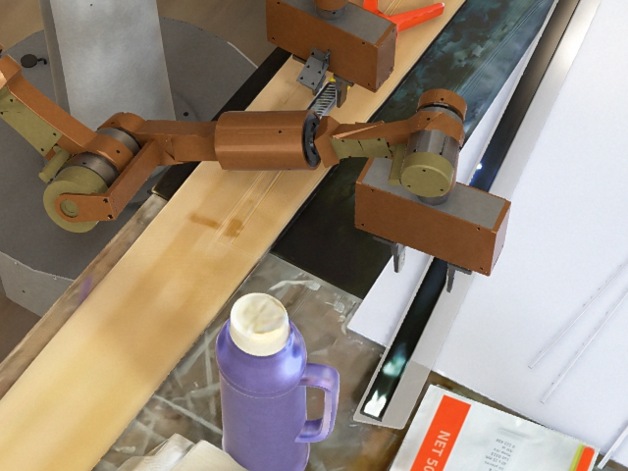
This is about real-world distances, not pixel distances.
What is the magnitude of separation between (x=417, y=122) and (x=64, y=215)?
13.85 inches

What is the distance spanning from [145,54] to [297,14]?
43.6cm

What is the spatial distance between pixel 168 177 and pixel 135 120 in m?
0.352

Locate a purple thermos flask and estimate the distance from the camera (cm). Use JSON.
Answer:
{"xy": [276, 380], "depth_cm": 145.9}

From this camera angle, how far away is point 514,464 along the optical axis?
1.655 meters

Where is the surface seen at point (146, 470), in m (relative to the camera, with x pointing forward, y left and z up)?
(1.650, 0.181, -0.255)

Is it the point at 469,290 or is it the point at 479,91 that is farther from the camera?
the point at 479,91

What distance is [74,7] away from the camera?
6.697 feet

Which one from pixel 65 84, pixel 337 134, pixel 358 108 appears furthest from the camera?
pixel 65 84

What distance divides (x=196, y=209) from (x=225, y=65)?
0.688 metres

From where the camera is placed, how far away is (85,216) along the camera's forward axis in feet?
4.801

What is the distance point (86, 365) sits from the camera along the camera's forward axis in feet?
5.722

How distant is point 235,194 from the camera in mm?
1880

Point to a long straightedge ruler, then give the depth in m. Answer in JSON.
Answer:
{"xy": [502, 167], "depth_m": 1.902}

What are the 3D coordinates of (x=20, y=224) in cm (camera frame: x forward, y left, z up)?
(232.9, 45.0, 1.7)

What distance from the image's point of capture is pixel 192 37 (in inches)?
100.12

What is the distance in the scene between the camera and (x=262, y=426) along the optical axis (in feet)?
5.023

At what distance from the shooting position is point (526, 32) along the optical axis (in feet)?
6.682

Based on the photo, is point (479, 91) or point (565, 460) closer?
point (565, 460)
